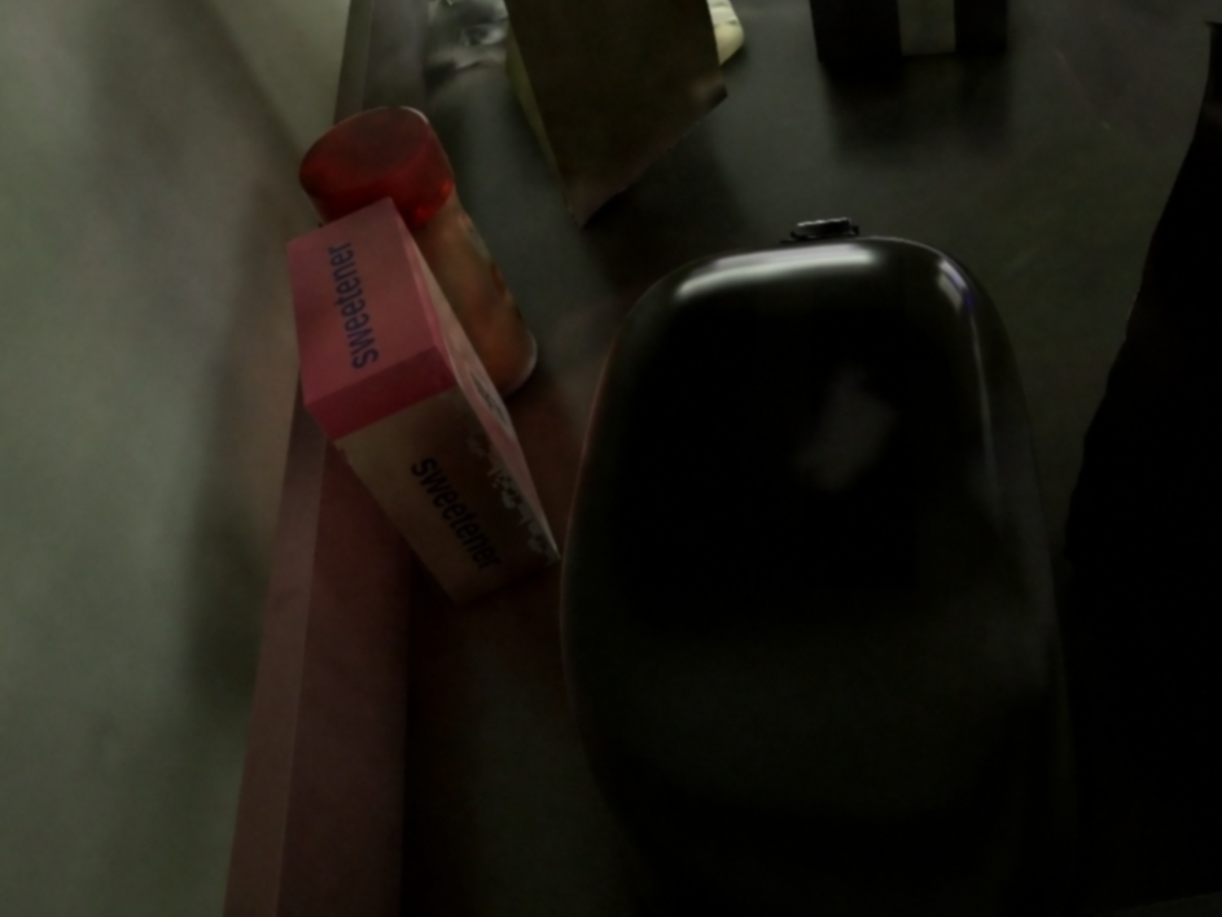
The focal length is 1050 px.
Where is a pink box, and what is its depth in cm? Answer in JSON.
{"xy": [419, 459], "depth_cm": 46.6}
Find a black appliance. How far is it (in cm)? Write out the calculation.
Pixel: (761, 765)
Endpoints: (560, 616), (1048, 555)
Apparent size = √((1048 - 560)² + (616 - 555)²) = 492 px
Actual size ≈ 14.5 cm
Depth = focal length × actual size / apparent size = 1050 × 14.5 / 492 = 30.9 cm
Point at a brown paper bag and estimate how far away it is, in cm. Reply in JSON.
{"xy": [632, 80], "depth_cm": 65.2}
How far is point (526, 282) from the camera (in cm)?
70.0
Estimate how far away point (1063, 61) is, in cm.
69.6
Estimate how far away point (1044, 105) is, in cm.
67.3
